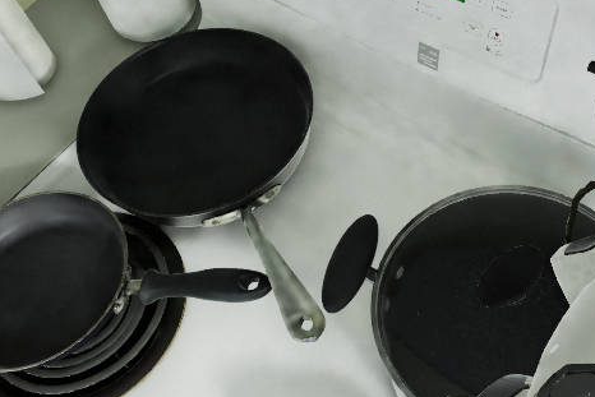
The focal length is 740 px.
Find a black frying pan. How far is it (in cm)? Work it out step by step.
Position in the image: (192, 106)
Edges: (198, 225), (308, 76)
Size in the image = sqrt((308 - 198)^2 + (225 - 76)^2) = 185 px
True size ≈ 21.1 cm
Distance from the camera = focal length * true size / size in the image = 740 * 21.1 / 185 = 84.4 cm
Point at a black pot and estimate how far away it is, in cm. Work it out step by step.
Position in the image: (336, 295)
Edges: (338, 311), (370, 214)
Size in the image = sqrt((370 - 338)^2 + (311 - 214)^2) = 102 px
True size ≈ 9.4 cm
Distance from the camera = focal length * true size / size in the image = 740 * 9.4 / 102 = 68.2 cm
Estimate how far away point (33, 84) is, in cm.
93.0
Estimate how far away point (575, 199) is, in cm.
47.3
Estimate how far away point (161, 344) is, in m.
0.753
